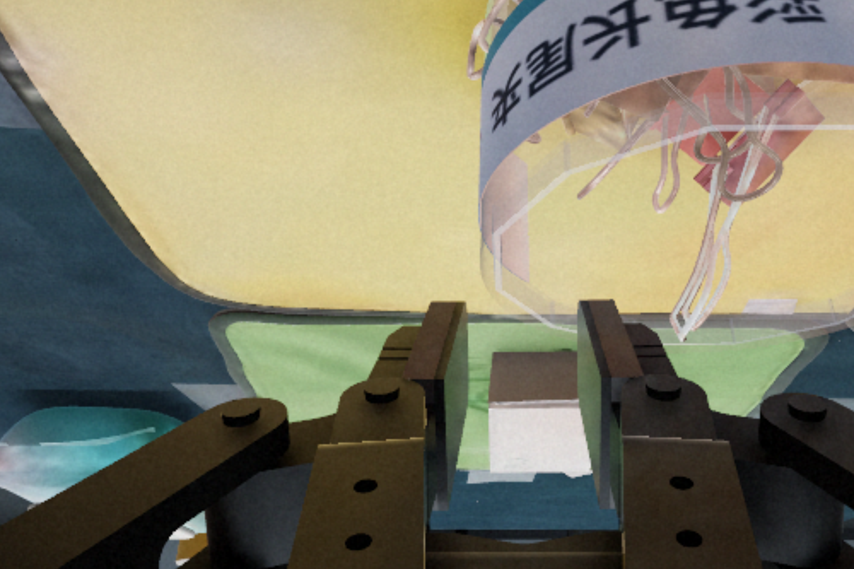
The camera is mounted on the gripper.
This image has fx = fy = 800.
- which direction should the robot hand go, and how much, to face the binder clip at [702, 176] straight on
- 43 mm right / 27 mm up
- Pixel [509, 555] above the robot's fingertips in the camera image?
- no
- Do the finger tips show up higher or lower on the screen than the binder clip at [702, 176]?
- lower
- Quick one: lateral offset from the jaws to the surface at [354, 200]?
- 54 mm left
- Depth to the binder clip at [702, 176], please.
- 192 mm
